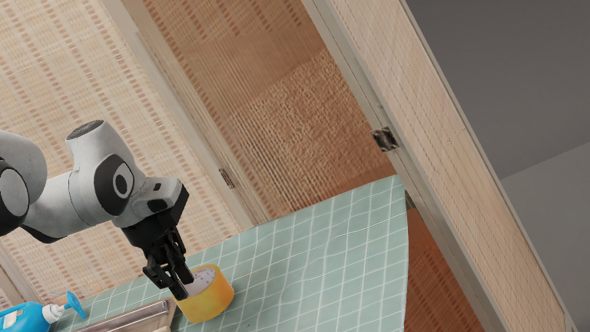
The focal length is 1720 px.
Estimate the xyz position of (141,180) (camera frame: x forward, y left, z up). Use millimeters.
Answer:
(2823, 251, -23)

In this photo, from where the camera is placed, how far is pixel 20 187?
2350mm

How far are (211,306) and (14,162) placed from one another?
606mm

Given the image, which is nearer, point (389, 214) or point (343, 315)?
point (343, 315)

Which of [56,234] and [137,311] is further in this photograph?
[137,311]

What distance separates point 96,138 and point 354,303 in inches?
19.39

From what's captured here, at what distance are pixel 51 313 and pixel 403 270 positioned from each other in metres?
0.746

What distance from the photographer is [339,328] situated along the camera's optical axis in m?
2.736

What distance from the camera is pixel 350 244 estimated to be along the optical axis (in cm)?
293.6

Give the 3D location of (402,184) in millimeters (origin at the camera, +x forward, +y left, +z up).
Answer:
(3015, -188, -33)

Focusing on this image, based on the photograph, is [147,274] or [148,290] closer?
[147,274]

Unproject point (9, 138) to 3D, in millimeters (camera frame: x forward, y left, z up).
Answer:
(2480, 411, 39)

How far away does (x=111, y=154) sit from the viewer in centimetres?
276.3

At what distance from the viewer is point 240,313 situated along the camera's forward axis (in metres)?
2.928

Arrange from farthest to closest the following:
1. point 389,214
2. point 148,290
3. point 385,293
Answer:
1. point 148,290
2. point 389,214
3. point 385,293

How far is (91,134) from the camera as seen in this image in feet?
9.052

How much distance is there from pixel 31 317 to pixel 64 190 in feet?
1.717

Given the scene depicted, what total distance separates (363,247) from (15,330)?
0.697m

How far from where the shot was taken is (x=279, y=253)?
303.0 centimetres

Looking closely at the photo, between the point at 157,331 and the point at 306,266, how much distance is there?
0.278 m

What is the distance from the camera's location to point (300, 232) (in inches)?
120.23

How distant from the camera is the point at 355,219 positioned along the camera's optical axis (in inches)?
117.74

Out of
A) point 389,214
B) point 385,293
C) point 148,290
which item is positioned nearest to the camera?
point 385,293
